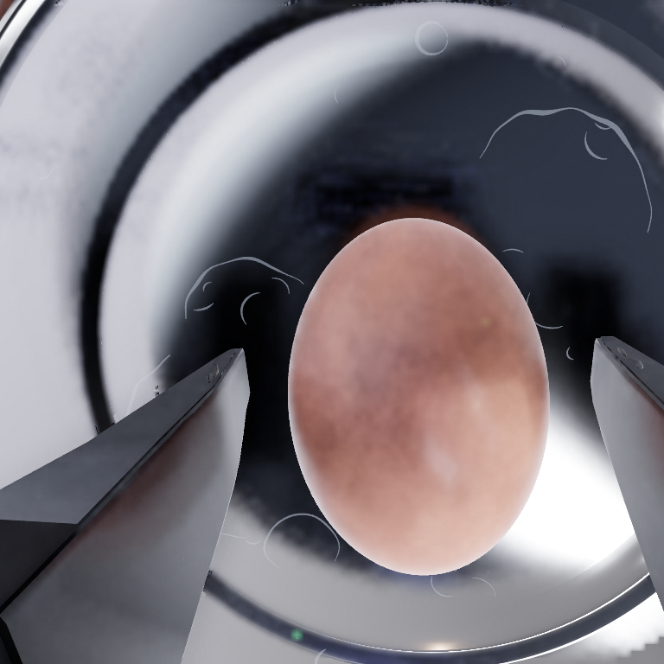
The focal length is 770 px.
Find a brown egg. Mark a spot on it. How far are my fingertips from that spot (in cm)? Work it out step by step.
Where the fingertips would meet: at (419, 373), depth ≈ 13.7 cm
Brown egg: at (398, 413), depth ≈ 10.6 cm
Ahead = object depth - fingertip depth = 10.6 - 13.7 = -3.1 cm
Right of the fingertips ≈ -0.4 cm
Down from the fingertips ≈ 0.4 cm
Distance = sqrt(ahead^2 + right^2 + down^2) = sqrt((-3.1)^2 + (-0.4)^2 + 0.4^2) = 3.2 cm
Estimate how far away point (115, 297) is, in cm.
14.6
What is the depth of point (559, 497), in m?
0.151
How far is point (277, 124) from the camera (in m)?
0.138
